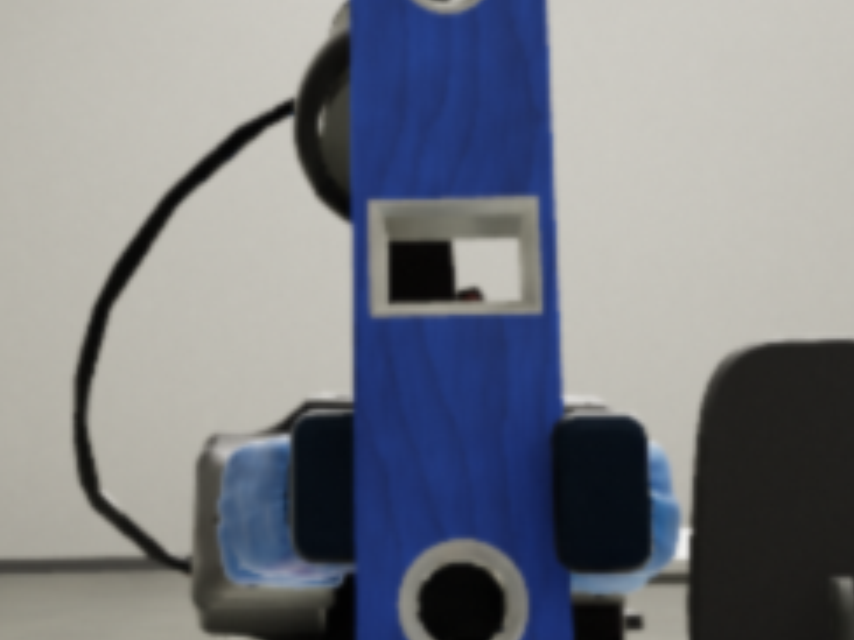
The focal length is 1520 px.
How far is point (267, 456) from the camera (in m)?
0.188
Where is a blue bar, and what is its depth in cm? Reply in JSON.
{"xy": [474, 162], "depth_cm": 18.0}
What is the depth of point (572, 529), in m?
0.168
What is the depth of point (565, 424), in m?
0.171
